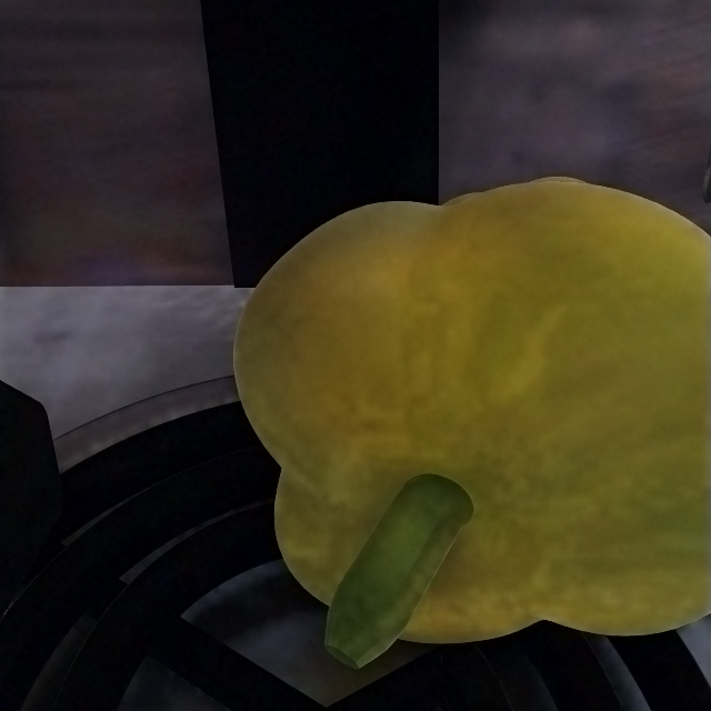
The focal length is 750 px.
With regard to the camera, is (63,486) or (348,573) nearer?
(348,573)

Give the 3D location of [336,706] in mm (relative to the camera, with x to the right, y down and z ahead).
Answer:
(-2, 40, 85)

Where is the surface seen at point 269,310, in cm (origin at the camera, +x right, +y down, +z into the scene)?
(-0.7, -0.4, 6.5)

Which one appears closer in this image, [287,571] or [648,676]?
[648,676]

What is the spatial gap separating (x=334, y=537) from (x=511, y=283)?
2.9cm

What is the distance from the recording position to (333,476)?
6.4cm

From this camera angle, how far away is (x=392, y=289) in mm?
62

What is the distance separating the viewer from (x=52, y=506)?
0.070m

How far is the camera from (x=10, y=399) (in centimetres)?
6.2

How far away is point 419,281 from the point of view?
61 millimetres

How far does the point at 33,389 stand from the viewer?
0.145 m

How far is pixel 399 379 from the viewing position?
6.1 cm

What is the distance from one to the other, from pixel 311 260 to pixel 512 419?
0.022m

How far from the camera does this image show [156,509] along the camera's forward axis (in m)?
0.099

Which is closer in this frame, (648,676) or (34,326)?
(648,676)

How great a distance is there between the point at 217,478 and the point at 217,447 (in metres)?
0.011

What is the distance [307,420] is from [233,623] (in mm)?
49
